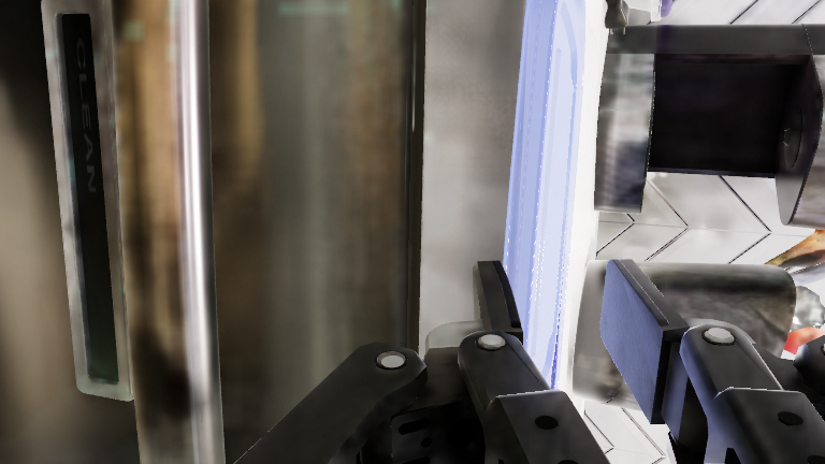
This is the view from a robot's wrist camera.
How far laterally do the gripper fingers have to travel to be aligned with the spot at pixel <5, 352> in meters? Just about 0.221 m left.
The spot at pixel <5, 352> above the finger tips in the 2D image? No.
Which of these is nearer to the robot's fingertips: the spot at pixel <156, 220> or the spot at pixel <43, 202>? The spot at pixel <156, 220> — that one's closer.
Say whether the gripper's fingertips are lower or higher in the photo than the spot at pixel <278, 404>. The gripper's fingertips are higher in the photo.
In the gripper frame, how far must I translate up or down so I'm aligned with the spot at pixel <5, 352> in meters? 0.087 m down in the tool frame.
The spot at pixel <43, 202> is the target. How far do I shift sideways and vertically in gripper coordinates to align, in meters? Go 0.190 m left and 0.015 m down.
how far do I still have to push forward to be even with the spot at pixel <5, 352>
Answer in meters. 0.118 m from the fingertips.
